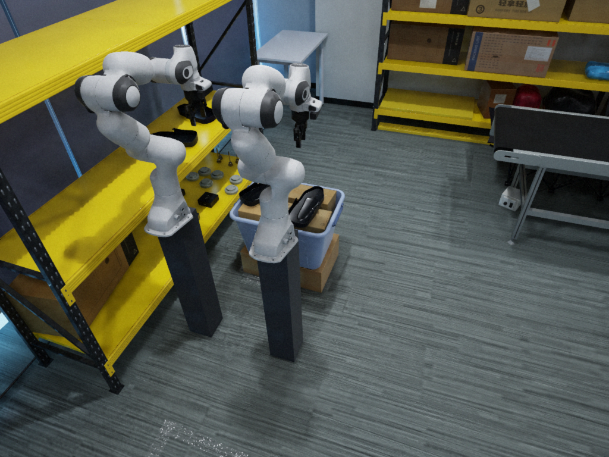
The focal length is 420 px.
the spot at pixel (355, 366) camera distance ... 2.23 meters
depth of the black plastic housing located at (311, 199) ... 2.44 meters
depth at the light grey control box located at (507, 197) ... 3.13 meters
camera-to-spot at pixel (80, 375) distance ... 2.23 meters
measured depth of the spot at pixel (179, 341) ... 2.37 meters
